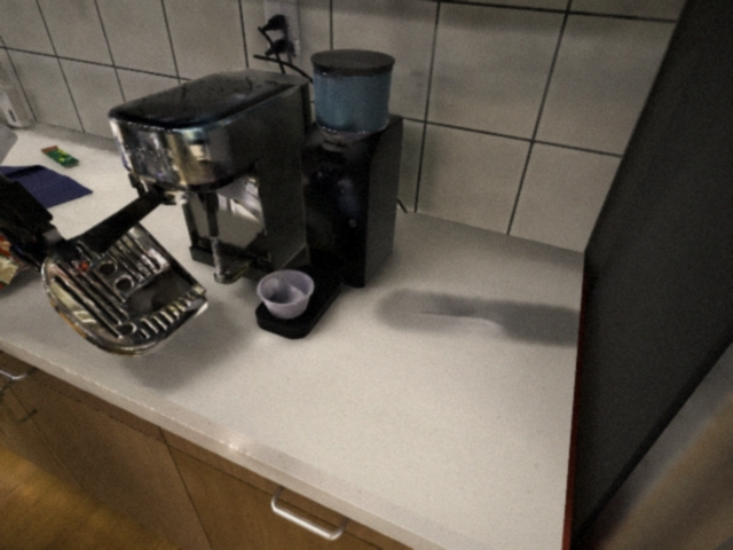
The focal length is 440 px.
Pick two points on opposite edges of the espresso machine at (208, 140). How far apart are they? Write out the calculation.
Physical size ≈ 31.8 cm
Opposite edges: (192, 257), (218, 72)
Size in pixels = √((218 - 192)² + (257 - 72)²) = 187 px
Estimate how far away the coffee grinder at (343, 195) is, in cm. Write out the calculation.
Physical size ≈ 37.3 cm
Opposite edges: (313, 328), (372, 75)
Size in pixels = √((372 - 313)² + (328 - 75)²) = 260 px
Distance from the camera = focal length × physical size / size in pixels = 440 × 37.3 / 260 = 63.1 cm
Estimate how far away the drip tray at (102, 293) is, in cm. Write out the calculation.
Physical size ≈ 18.8 cm
Opposite edges: (69, 238), (170, 339)
Size in pixels = √((170 - 69)² + (339 - 238)²) = 143 px
Distance from the camera = focal length × physical size / size in pixels = 440 × 18.8 / 143 = 57.8 cm
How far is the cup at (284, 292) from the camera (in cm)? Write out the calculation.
Physical size ≈ 8.2 cm
Opposite edges: (259, 281), (307, 302)
Size in pixels = √((307 - 259)² + (302 - 281)²) = 52 px
Distance from the camera = focal length × physical size / size in pixels = 440 × 8.2 / 52 = 69.4 cm
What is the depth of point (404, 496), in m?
0.491
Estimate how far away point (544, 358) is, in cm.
66.0
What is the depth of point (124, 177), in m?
1.079
